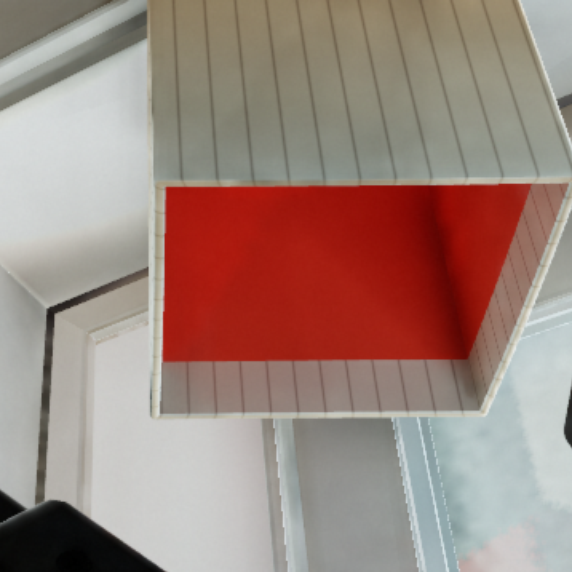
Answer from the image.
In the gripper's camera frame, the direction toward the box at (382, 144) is up.
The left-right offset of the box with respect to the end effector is 2 cm to the right.
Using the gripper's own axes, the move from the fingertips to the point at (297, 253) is 2 cm to the right, 3 cm down and 9 cm forward.
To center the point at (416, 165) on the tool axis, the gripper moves 3 cm to the right and 1 cm up.
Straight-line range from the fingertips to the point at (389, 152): 4 cm.
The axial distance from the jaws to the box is 3 cm.
